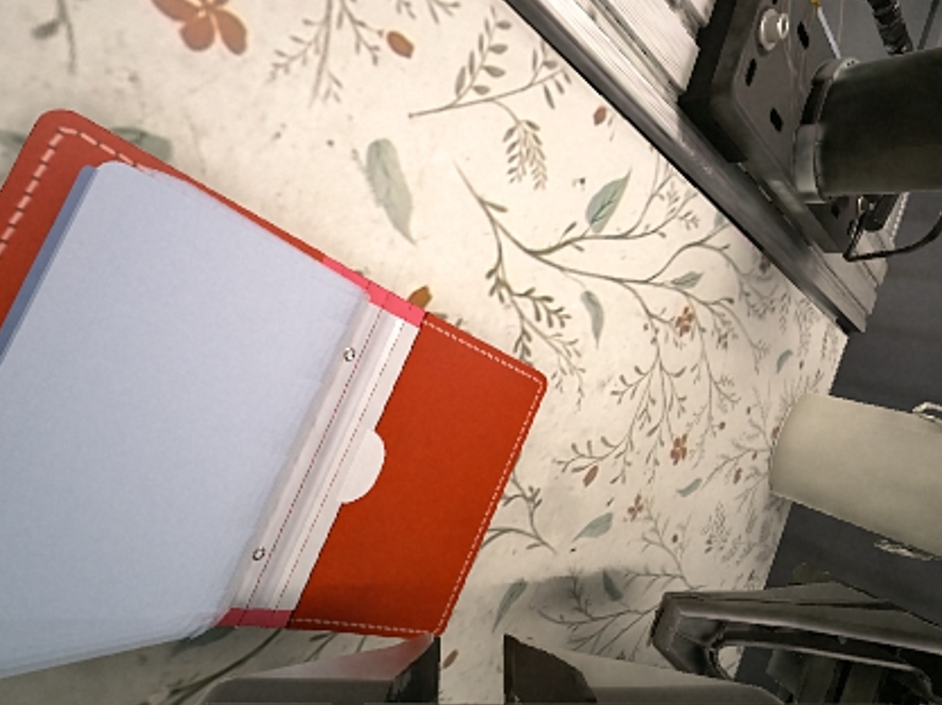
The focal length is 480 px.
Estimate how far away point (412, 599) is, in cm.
16.6
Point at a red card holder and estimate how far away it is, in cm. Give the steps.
Pixel: (86, 493)
Endpoints: (45, 668), (279, 228)
Apparent span = √((279 - 45)² + (668 - 228)²) = 498 px
True span ≈ 9.8 cm
Distance from the camera = focal length · true span / apparent span = 480 · 9.8 / 498 = 9.4 cm
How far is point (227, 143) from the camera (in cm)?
11.3
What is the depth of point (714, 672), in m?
0.143
